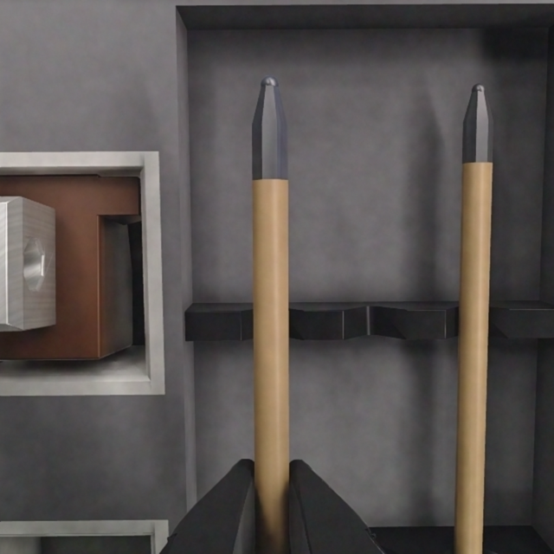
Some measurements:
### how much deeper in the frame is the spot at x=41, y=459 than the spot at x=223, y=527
about 0.054 m

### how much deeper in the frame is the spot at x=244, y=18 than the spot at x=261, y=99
about 0.041 m

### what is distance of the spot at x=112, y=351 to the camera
about 0.169 m

